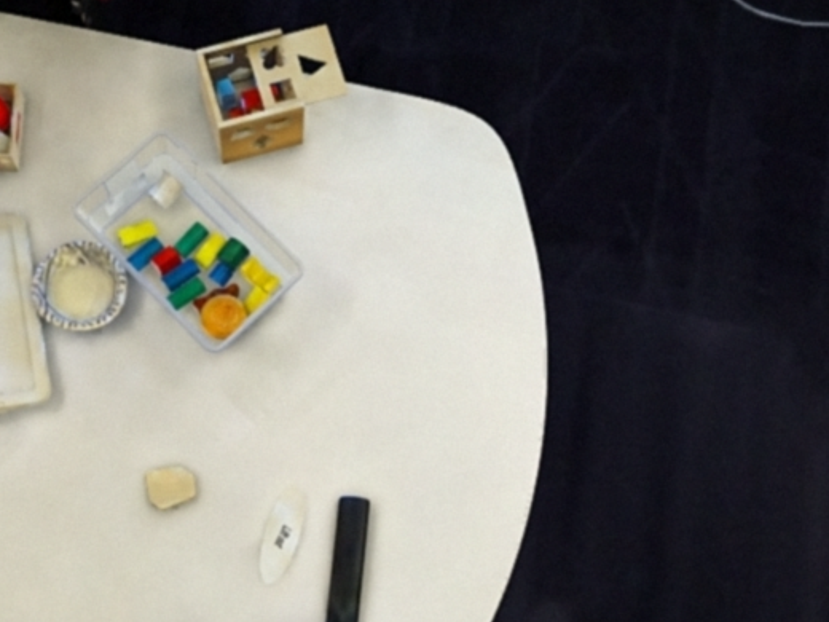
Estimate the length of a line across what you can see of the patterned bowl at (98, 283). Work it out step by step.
True span: about 14.8 cm
Opposite edges: (47, 256), (111, 320)
Span in the image = sqrt((111 - 47)^2 + (320 - 256)^2) = 91 px
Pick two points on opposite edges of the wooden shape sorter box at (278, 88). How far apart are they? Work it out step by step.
True span: about 22.3 cm
Opposite edges: (205, 108), (340, 72)
Span in the image = sqrt((340 - 205)^2 + (108 - 72)^2) = 140 px
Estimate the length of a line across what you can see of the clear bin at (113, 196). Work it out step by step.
True span: about 33.0 cm
Opposite edges: (114, 167), (261, 313)
Span in the image = sqrt((261 - 114)^2 + (313 - 167)^2) = 207 px
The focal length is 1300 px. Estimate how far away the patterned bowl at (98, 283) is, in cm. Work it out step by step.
Depth = focal length * true span / span in the image = 1300 * 14.8 / 91 = 211.4 cm
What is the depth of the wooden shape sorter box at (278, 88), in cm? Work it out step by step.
Depth = focal length * true span / span in the image = 1300 * 22.3 / 140 = 207.1 cm
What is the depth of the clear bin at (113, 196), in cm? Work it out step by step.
Depth = focal length * true span / span in the image = 1300 * 33.0 / 207 = 207.2 cm
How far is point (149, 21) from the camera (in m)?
3.064
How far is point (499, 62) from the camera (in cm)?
303.9
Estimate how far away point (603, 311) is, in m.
2.873
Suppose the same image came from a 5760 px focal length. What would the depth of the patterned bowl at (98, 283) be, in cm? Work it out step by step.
Depth = focal length * true span / span in the image = 5760 * 14.8 / 91 = 936.8 cm
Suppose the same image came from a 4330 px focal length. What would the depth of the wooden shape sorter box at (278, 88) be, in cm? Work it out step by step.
Depth = focal length * true span / span in the image = 4330 * 22.3 / 140 = 689.7 cm
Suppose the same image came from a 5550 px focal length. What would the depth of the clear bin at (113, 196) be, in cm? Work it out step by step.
Depth = focal length * true span / span in the image = 5550 * 33.0 / 207 = 884.8 cm
